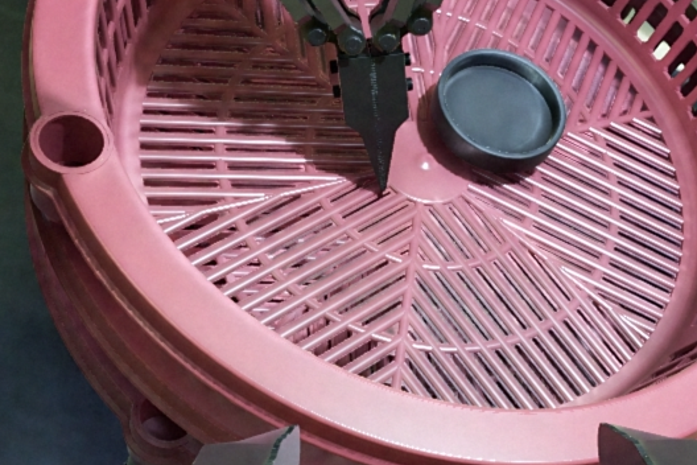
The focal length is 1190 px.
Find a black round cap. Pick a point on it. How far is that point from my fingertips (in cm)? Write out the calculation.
Where the fingertips would meet: at (448, 438), depth ≈ 23.5 cm
Black round cap: at (514, 103), depth ≈ 49.9 cm
Ahead = object depth - fingertip depth = 49.9 - 23.5 = 26.4 cm
Right of the fingertips ≈ 3.7 cm
Down from the fingertips ≈ -10.7 cm
Straight-line distance = sqrt(ahead^2 + right^2 + down^2) = sqrt(26.4^2 + 3.7^2 + (-10.7)^2) = 28.7 cm
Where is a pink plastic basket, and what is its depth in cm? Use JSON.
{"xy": [267, 374], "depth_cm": 35.7}
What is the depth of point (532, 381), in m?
0.452
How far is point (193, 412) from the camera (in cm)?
38.9
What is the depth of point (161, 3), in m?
0.481
